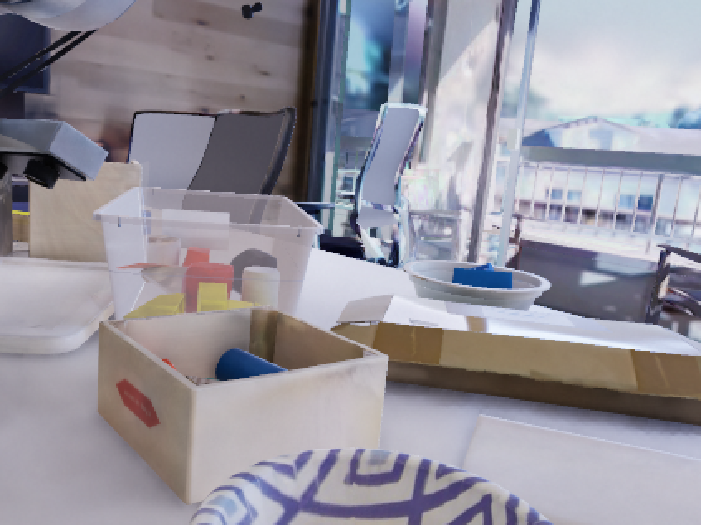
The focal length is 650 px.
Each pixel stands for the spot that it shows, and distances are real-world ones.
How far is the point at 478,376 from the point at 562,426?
2.86 inches

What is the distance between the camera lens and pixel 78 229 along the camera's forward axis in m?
0.839

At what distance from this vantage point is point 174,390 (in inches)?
12.81

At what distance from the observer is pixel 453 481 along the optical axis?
305 mm

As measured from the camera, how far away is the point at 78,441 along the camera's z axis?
37.6cm

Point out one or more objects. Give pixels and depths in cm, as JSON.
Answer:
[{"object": "brown cardboard package", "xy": [458, 348], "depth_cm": 50.2}]

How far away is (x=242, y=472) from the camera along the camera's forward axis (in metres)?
0.285

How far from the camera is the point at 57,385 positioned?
1.492 feet

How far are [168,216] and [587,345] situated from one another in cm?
54.6

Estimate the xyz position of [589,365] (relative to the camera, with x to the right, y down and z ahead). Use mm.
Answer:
(175, 76, 492)

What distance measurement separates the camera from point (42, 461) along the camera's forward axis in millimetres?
349

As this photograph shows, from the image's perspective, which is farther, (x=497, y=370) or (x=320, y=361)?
(x=497, y=370)

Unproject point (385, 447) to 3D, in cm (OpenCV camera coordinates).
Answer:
(2.1, 11.7, 41.1)

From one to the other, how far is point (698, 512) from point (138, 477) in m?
0.298

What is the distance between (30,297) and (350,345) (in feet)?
1.326

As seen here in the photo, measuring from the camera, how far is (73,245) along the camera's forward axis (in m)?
0.841
